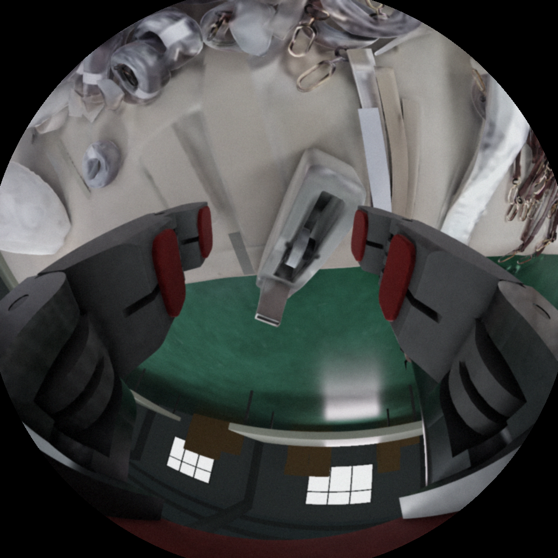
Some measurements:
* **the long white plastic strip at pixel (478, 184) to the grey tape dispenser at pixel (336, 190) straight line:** 22.3cm.
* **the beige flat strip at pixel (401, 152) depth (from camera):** 16.9cm.
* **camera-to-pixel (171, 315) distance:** 6.4cm.
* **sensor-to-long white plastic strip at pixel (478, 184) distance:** 15.3cm.
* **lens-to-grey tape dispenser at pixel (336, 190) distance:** 14.9cm.
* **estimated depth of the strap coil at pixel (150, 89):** 12.9cm.
